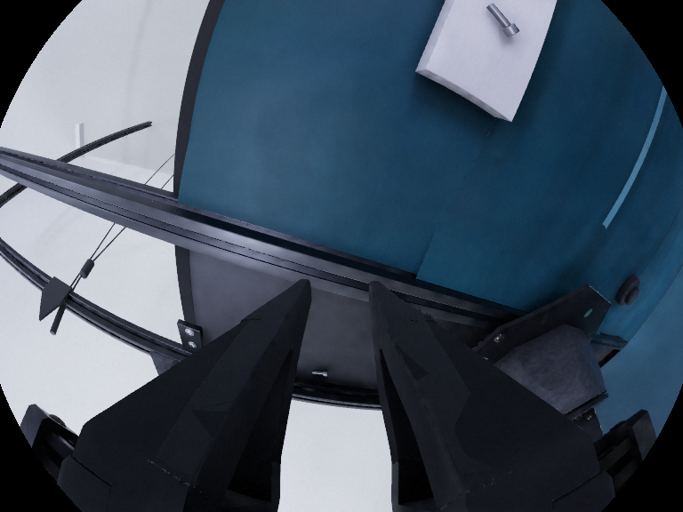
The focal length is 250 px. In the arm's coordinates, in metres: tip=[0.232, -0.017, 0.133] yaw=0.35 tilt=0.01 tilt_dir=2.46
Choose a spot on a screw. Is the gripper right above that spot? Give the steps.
Screw: pixel (508, 28)
Spot straight below the gripper: (339, 225)
Offset right in the picture ≈ 0.064 m
Offset up in the picture ≈ 0.101 m
Picture right, in the arm's axes = (cos(yaw), sin(yaw)) = (cos(0.35), sin(0.35)) = (0.939, 0.343)
Picture up, in the arm's axes = (-sin(yaw), cos(yaw)) = (-0.343, 0.939)
Move = offset right × picture right + offset up × picture up = 0.064 × (0.939, 0.343) + 0.101 × (-0.343, 0.939) = (0.025, 0.117) m
Goal = tip + move = (0.232, -0.017) + (0.025, 0.117) = (0.257, 0.100) m
Distance to move = √(0.025² + 0.117²) = 0.120 m
Lined up (within 0.02 m)? 0.120 ≥ 0.02, so no
